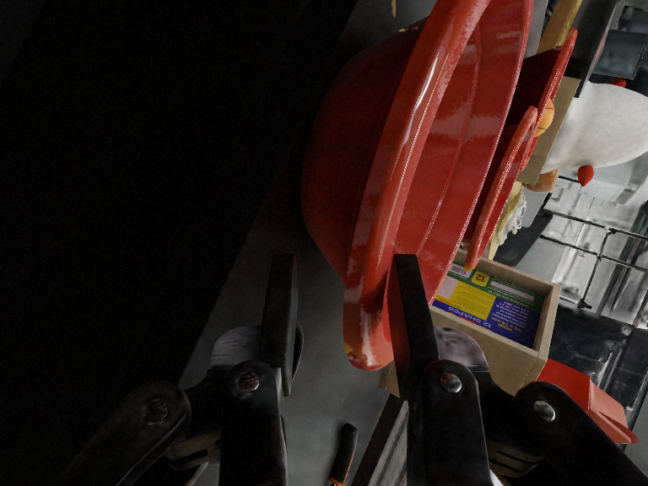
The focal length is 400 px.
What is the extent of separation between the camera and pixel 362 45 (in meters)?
0.17

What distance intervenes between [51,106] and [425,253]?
0.707 ft

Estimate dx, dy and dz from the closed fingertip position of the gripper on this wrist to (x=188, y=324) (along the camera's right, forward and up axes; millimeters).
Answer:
(-55, 16, -20)

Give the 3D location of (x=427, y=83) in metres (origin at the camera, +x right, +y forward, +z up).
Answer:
(0.025, 0.095, 0.038)

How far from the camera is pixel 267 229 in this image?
153 mm

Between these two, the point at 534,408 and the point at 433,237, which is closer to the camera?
the point at 534,408

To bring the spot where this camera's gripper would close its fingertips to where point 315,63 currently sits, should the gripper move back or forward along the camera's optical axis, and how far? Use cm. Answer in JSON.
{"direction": "forward", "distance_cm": 2.2}

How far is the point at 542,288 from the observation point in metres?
0.46

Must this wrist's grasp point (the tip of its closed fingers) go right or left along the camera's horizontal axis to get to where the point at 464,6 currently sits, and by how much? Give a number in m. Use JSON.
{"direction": "right", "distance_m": 0.029}

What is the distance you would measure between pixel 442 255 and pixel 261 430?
0.18m

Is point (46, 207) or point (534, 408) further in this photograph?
point (46, 207)

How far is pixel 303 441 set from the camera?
0.968 ft

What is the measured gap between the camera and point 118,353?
0.15m

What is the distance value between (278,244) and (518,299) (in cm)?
37.4

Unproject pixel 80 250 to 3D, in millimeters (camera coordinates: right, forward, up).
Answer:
(-105, 171, -3)

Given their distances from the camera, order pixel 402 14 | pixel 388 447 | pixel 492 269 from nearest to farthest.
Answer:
pixel 402 14, pixel 492 269, pixel 388 447

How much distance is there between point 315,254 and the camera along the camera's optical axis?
0.20m

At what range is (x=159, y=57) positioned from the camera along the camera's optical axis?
0.595 feet

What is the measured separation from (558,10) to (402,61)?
2.354 ft

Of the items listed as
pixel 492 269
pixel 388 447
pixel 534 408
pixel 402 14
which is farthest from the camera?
pixel 388 447

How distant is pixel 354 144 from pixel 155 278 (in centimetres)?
9.1

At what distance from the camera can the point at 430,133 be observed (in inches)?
8.98

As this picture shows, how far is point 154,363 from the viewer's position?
0.15 metres

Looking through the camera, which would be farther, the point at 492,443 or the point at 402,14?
the point at 402,14

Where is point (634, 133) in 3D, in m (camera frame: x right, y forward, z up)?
(0.558, 0.716, 0.197)

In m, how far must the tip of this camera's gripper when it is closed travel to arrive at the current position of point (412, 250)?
0.12

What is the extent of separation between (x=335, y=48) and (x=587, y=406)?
14.96 inches
